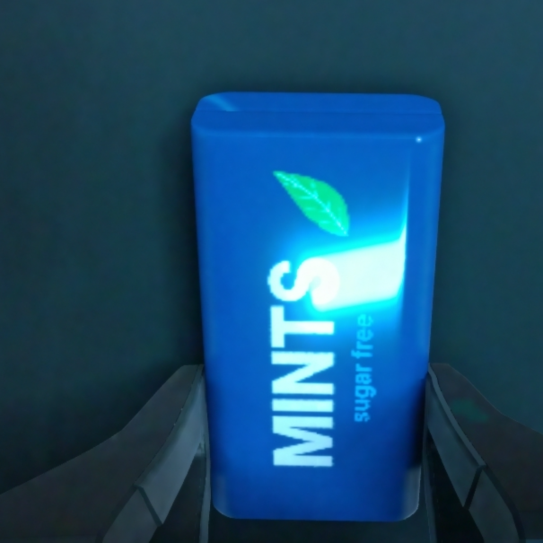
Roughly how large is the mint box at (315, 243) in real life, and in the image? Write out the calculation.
True size ≈ 7.9 cm
Endpoints: (312, 520), (318, 92)
Apparent size = √((318 - 312)² + (520 - 92)²) = 428 px
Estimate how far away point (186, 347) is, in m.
0.190
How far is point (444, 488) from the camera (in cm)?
16.3
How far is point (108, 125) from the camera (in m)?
0.169
